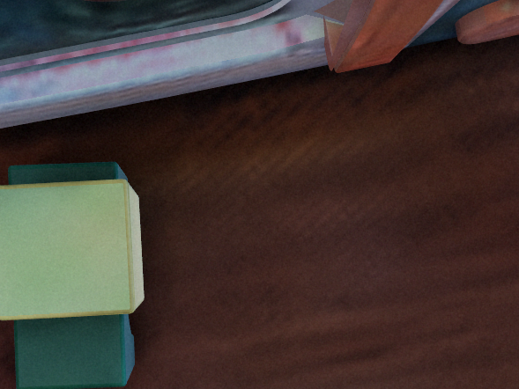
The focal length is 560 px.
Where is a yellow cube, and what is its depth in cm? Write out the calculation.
Position in the image: (40, 258)
Opposite edges: (63, 182), (70, 316)
Size in the image = sqrt((70 - 63)^2 + (316 - 182)^2) = 134 px
Real size ≈ 2.9 cm
Distance from the camera = focal length * real size / size in the image = 560 * 2.9 / 134 = 12.1 cm
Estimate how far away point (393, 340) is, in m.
0.181
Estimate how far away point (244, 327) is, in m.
0.180
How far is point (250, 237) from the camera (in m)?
0.181
